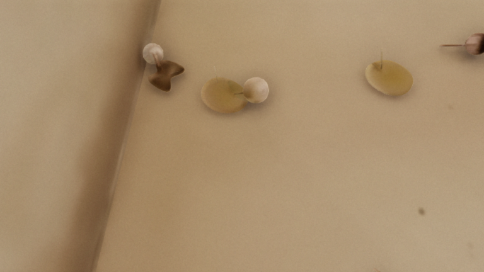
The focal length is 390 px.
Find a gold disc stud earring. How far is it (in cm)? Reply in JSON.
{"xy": [387, 72], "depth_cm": 14.8}
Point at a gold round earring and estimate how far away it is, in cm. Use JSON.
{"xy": [224, 97], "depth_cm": 14.3}
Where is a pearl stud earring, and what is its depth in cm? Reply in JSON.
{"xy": [259, 92], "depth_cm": 13.6}
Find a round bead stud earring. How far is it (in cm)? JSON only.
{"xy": [478, 41], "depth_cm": 14.6}
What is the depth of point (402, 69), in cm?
14.8
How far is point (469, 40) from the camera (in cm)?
14.8
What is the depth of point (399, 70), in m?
0.148
